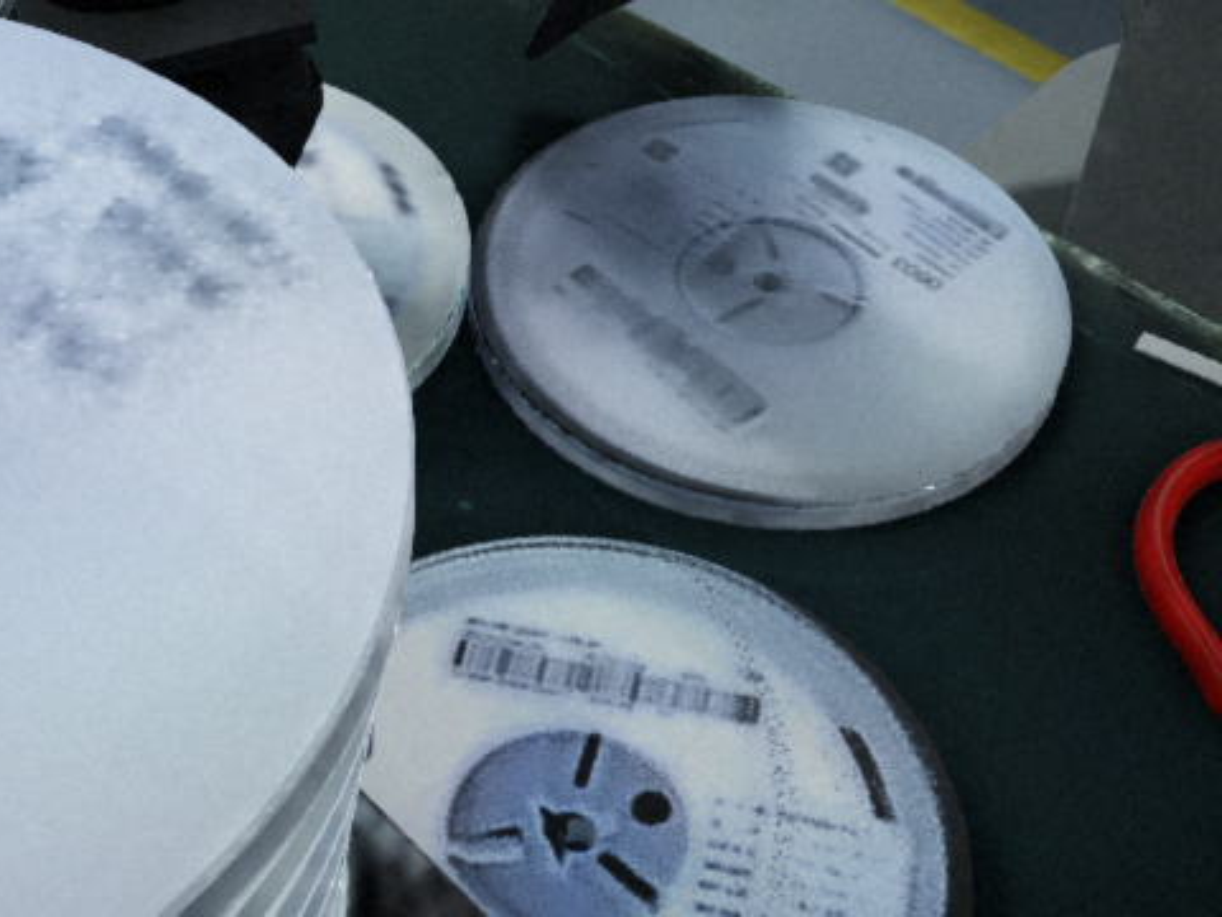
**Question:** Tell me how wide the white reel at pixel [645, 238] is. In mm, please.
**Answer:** 177

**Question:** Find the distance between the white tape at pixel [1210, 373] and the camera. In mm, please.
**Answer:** 618

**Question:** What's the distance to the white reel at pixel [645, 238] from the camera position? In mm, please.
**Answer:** 642

